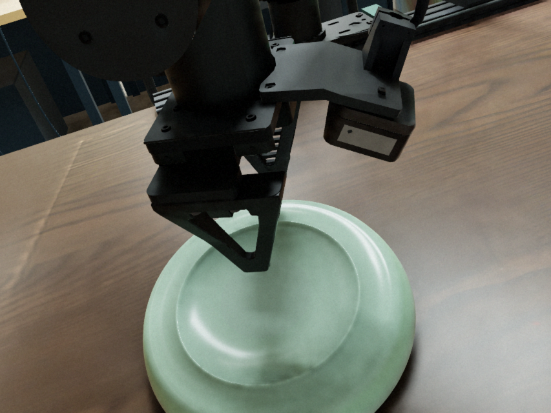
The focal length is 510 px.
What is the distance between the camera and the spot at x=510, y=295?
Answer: Approximately 34.1 cm.
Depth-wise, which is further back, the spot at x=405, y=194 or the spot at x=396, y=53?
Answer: The spot at x=405, y=194.
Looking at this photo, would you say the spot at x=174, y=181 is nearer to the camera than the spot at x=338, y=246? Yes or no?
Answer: Yes.
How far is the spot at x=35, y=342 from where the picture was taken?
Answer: Approximately 39.6 cm.
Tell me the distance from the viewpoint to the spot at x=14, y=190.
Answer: Approximately 59.9 cm.
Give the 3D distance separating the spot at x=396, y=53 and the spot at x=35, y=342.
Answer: Approximately 33.7 cm.
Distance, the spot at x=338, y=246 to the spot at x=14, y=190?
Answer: Approximately 43.7 cm.
